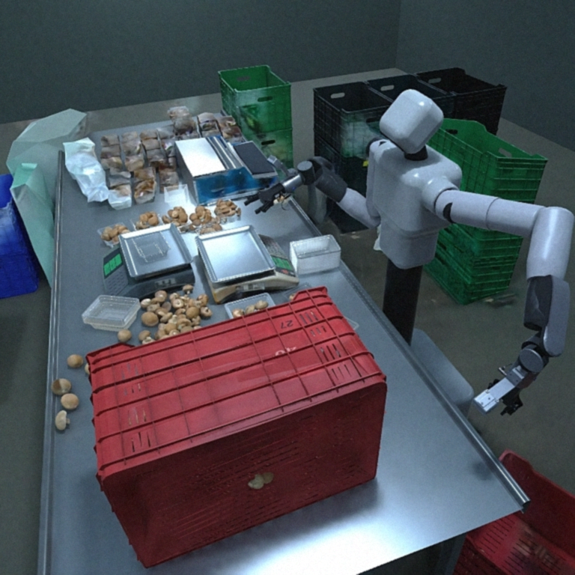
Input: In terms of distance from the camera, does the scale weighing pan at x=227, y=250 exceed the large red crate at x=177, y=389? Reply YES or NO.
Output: YES
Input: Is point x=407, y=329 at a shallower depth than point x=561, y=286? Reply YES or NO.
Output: NO
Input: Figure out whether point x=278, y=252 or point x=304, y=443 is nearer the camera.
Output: point x=304, y=443
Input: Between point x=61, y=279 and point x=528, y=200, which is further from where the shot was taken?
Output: point x=528, y=200
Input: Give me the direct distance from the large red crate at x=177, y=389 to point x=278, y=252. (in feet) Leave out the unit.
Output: 3.5
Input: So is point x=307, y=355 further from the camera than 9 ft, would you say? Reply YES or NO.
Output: NO
